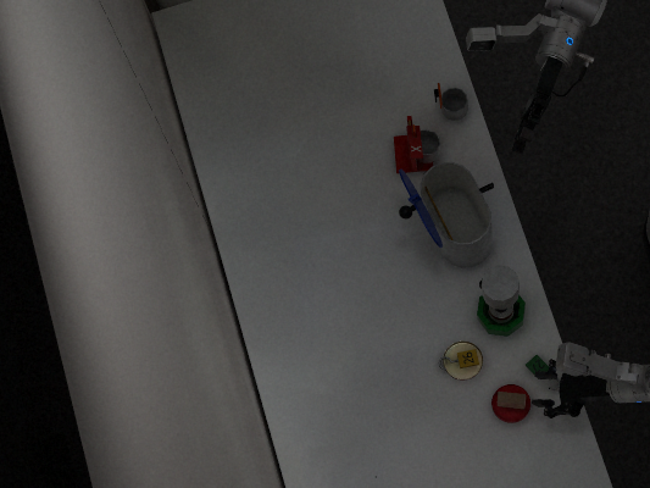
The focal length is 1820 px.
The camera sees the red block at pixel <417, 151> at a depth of 303 cm.
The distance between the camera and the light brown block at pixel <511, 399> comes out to 292 cm.
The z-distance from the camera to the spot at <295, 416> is 299 cm.
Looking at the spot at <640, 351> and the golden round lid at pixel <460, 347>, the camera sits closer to the golden round lid at pixel <460, 347>.
